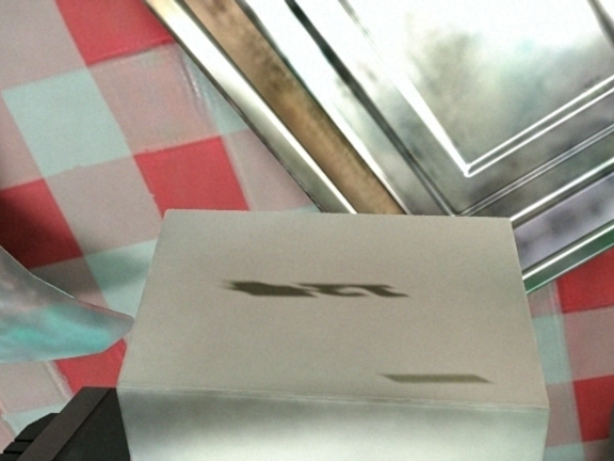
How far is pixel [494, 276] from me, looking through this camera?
143 mm
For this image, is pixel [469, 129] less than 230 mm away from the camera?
No
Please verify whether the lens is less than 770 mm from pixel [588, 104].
Yes
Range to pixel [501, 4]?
294 mm
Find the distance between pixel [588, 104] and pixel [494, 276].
191 mm
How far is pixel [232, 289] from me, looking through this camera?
140 mm
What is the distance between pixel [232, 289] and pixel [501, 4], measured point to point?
198 mm
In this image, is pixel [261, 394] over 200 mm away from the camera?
No
